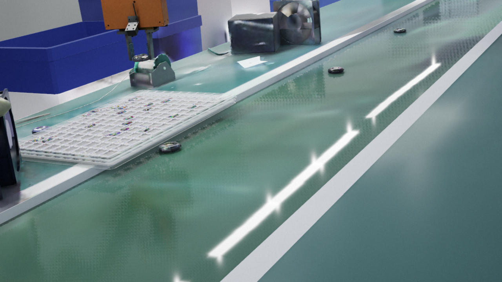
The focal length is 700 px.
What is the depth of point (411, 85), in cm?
178.2
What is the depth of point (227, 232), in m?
1.039
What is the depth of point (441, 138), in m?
1.305
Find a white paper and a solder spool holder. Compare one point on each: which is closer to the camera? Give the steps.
White paper: at (243, 63), depth ≈ 214.8 cm
Solder spool holder: at (152, 73), depth ≈ 193.5 cm
Comparison: 193.5 < 214.8
Answer: solder spool holder
